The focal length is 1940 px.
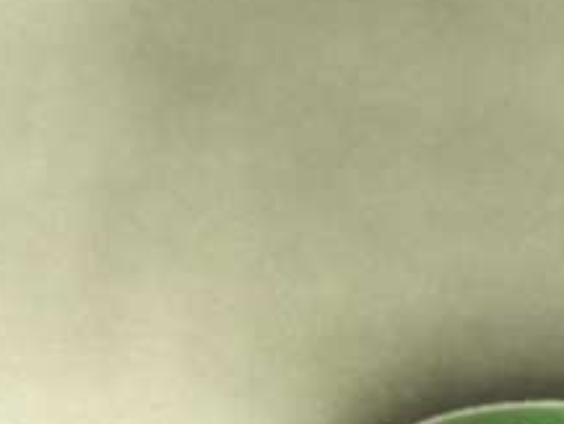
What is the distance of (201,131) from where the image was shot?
224 mm

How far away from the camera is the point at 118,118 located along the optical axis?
0.725 feet

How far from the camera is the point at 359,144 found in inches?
8.91

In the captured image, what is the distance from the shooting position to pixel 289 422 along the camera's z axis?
238 mm

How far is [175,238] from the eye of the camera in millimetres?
227

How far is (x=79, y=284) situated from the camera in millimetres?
227

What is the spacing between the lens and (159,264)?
0.228 m

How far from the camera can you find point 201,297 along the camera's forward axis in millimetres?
231

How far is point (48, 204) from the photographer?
8.76 inches

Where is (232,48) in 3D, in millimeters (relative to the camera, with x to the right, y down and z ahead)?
(-6, -19, 221)
